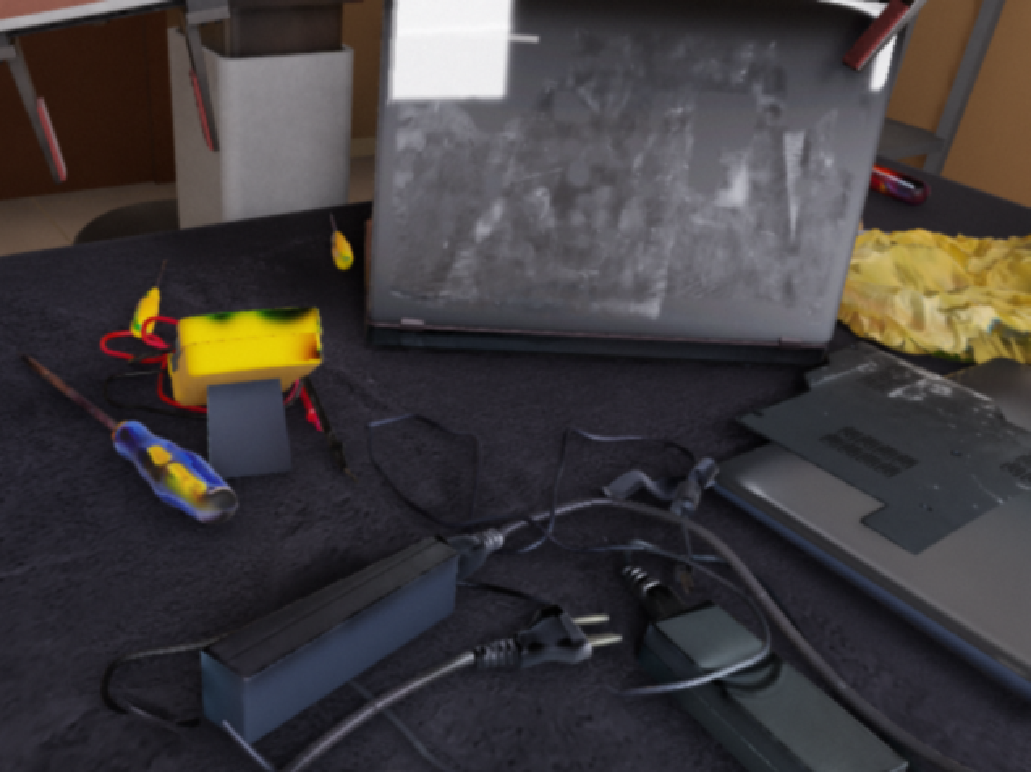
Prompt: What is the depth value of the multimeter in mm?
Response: The z-distance from the camera to the multimeter is 535 mm.

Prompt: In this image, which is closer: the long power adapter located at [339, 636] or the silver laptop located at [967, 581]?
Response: Of the long power adapter located at [339, 636] and the silver laptop located at [967, 581], the camera is closer to the long power adapter.

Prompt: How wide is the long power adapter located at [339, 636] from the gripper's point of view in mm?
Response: To grasp the long power adapter located at [339, 636], the gripper must open about 43 mm.

